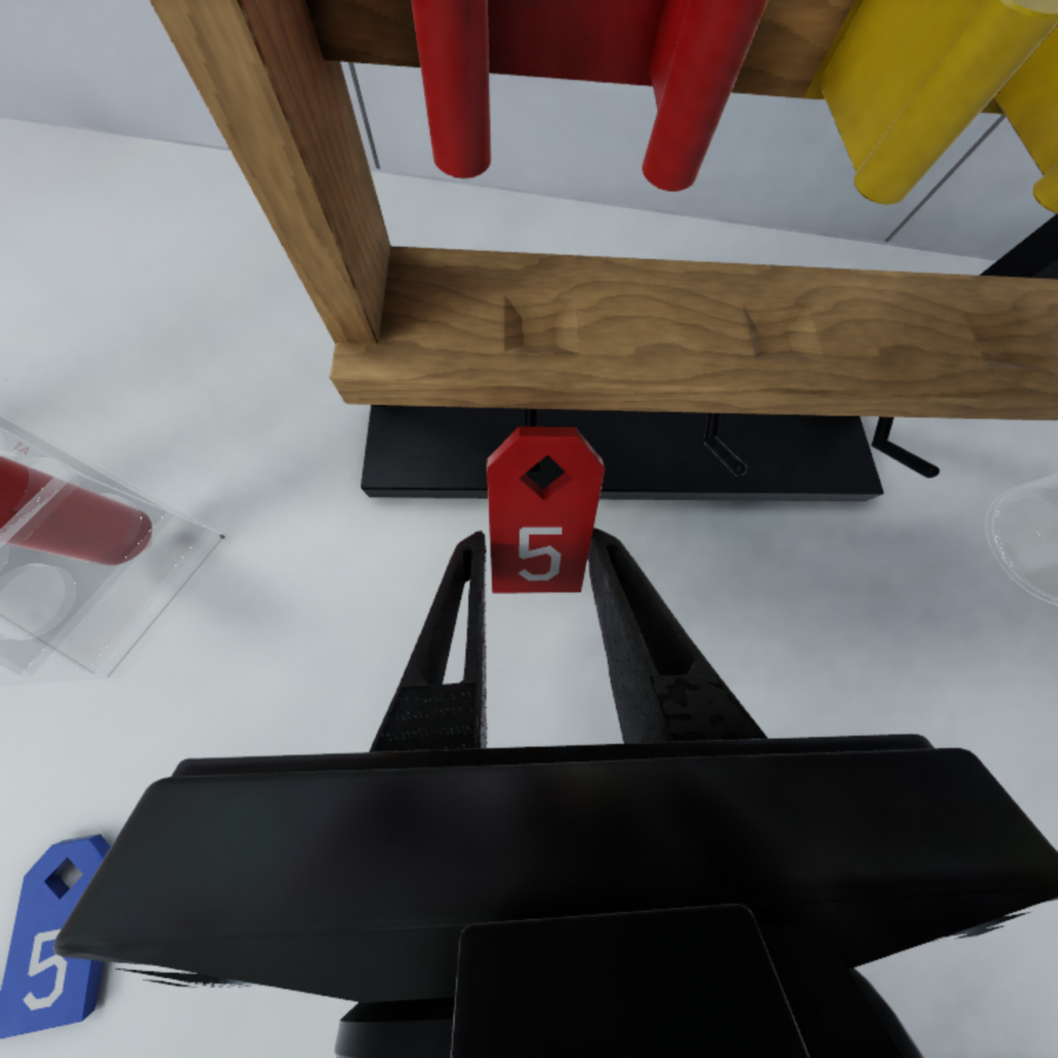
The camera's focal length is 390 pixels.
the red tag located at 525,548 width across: 3.0 centimeters
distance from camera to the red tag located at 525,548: 11.6 centimeters
